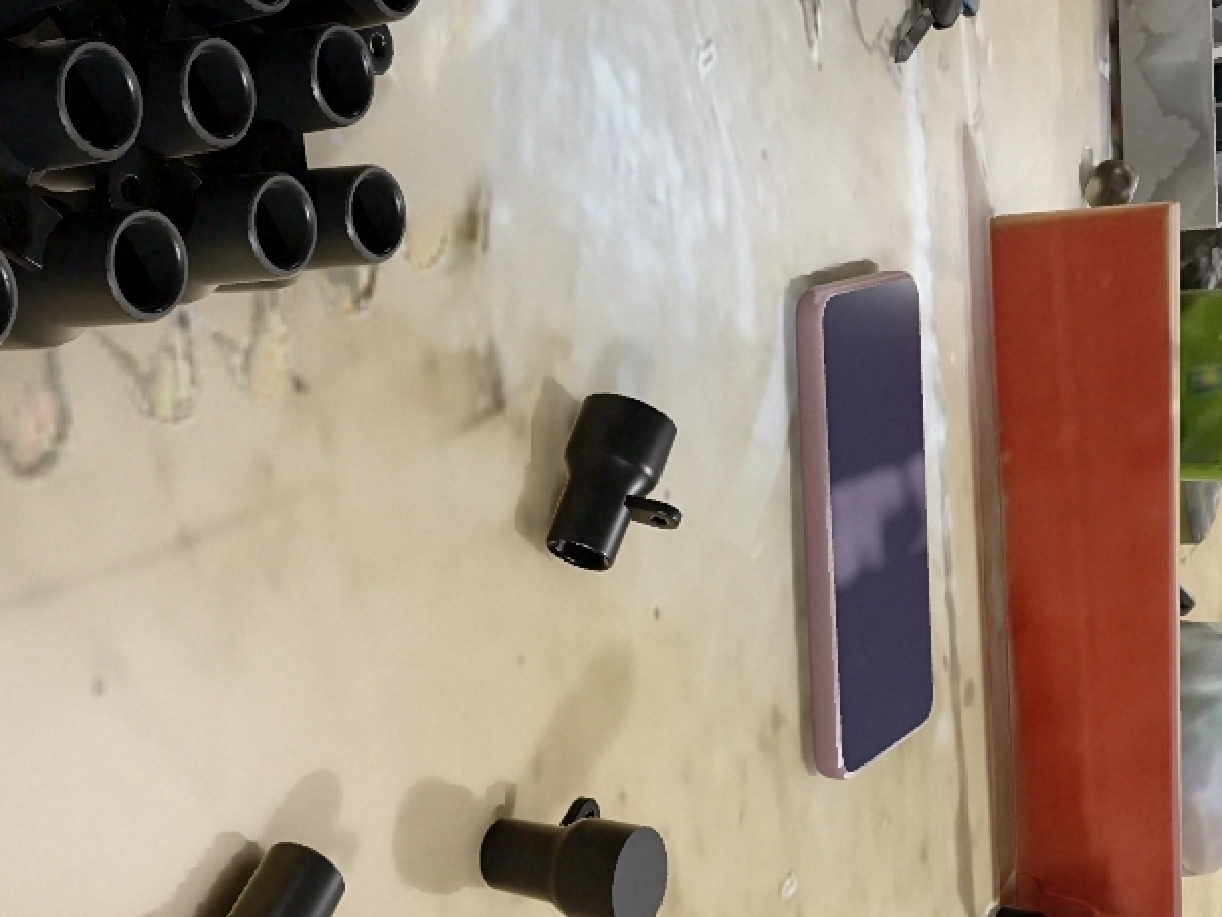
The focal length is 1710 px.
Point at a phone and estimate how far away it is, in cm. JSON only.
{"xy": [879, 699], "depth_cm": 59.4}
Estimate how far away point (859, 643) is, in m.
0.580
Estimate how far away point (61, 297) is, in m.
0.275
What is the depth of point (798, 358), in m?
0.553
